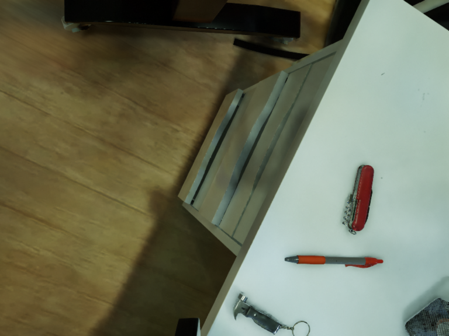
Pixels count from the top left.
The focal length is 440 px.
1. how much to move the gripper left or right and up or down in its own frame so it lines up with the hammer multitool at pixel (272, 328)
2.9 cm right and 19.6 cm down
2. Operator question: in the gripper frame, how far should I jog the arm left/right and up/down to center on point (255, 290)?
0.7 cm right and 15.0 cm down
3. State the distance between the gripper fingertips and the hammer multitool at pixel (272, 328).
43.7 cm
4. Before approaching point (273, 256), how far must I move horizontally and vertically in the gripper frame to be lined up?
3.2 cm right and 10.7 cm down
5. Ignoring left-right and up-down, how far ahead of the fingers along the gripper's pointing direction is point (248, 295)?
40.3 cm
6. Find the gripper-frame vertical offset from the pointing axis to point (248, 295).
15.6 cm down
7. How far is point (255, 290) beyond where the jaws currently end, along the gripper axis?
40.5 cm
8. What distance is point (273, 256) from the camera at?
58.6 cm
